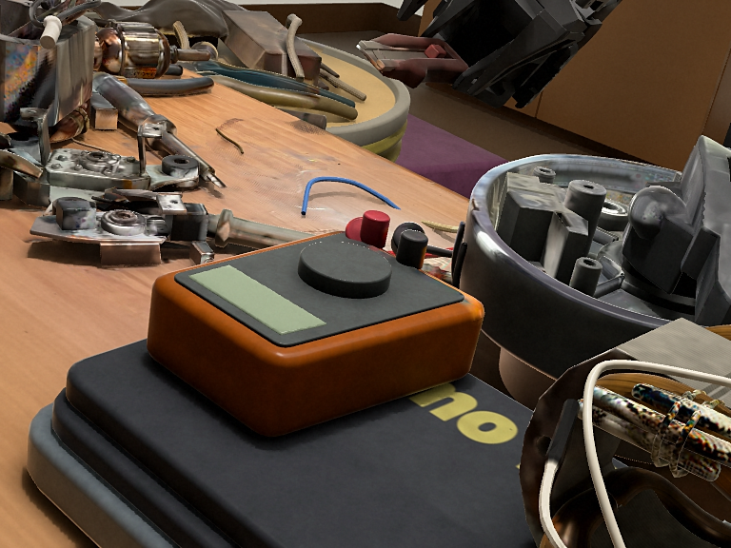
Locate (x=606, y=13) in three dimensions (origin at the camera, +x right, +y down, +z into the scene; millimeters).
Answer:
(202, -218, 828)

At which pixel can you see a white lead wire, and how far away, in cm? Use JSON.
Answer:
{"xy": [552, 453], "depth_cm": 17.2}

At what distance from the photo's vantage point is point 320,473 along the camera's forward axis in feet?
0.778

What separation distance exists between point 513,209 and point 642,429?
16.1 centimetres

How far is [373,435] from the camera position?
256mm

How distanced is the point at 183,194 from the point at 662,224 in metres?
0.234

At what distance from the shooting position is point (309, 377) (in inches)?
9.53

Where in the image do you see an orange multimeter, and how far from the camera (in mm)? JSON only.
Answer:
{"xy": [298, 304], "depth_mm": 259}

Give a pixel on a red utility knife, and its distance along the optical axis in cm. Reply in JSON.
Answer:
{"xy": [419, 68], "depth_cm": 59.5}

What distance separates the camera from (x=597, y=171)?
0.399m

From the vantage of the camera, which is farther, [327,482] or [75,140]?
[75,140]

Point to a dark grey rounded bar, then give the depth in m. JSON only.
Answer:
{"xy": [202, 82], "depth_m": 0.607}

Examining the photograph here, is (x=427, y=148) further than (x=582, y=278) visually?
Yes

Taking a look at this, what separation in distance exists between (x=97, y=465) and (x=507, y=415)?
111 millimetres

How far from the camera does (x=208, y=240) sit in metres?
0.421

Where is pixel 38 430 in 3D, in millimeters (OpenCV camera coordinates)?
(-85, 41, 257)

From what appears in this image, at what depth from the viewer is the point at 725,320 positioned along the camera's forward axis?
279 mm

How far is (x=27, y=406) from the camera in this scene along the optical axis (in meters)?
0.293

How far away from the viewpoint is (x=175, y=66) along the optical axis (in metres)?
0.630

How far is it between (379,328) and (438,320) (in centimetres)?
2.0

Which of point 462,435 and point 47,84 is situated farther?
point 47,84
